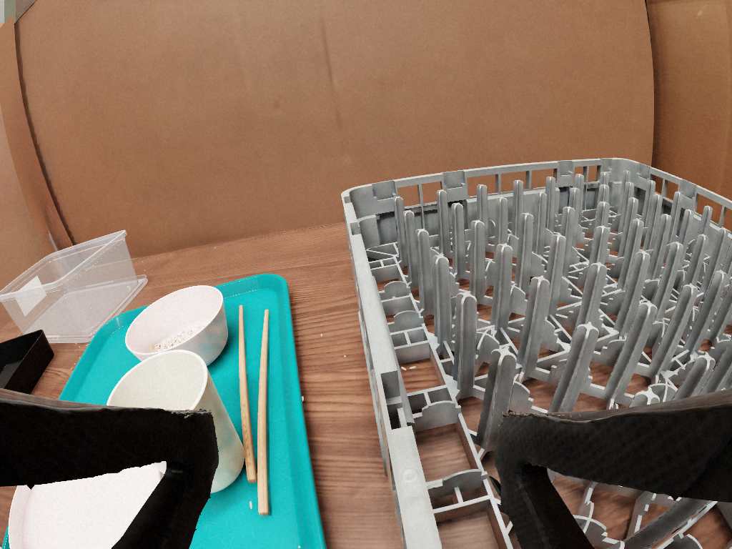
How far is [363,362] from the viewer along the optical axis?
292mm

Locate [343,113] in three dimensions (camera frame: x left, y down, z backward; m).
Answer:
(0.038, -0.269, -0.513)

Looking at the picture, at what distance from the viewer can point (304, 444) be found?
0.663 feet

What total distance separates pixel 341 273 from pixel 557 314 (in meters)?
0.272

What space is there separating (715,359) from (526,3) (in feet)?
1.915

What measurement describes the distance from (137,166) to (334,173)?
0.422 meters

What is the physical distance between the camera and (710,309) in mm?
162

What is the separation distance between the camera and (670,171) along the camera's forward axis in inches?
19.30

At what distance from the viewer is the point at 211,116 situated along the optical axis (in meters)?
0.513

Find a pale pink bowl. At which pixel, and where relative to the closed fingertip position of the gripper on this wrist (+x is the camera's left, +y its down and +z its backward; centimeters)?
[194,311], offset (20.3, 0.6, -29.6)

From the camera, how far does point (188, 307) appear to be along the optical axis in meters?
0.360

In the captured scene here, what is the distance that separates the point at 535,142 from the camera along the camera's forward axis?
52.1cm

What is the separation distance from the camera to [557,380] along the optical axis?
21.5cm

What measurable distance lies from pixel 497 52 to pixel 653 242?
0.386 meters

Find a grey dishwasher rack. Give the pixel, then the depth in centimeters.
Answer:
(707, 278), 22.9 centimeters

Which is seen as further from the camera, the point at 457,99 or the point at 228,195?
the point at 228,195

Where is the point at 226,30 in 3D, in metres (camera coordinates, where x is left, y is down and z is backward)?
(0.241, -0.421, -0.434)

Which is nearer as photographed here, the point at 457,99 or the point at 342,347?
the point at 342,347

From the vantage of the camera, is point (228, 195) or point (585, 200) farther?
point (228, 195)

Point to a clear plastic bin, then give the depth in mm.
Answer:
(75,306), 357 mm
